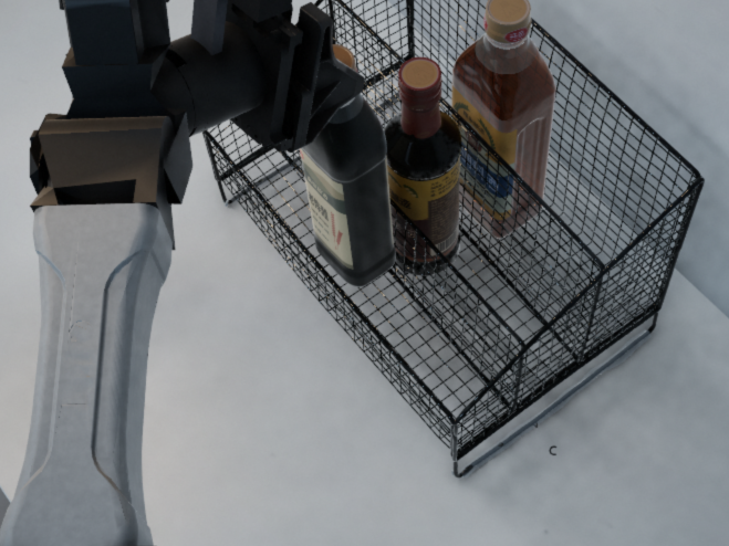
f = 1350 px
1. What is the distance between the camera and pixel <531, 536>, in mm?
1099 mm
2. Find the real distance, not the image one, between the black wire rack @ <496, 448> and pixel <191, 333>. Answer in mm.
291 mm
3. In three-dimensional space, how far apart are the black seasoning bottle @ <356, 144> and pixel <461, 284>, in mm?
307 mm
4. From the viewpoint of this shot, is the black seasoning bottle @ <356, 144> under 390 mm away? Answer yes or no.
no
5. Which is more close to camera, the black wire rack @ <496, 448> or pixel <440, 59>?
the black wire rack @ <496, 448>
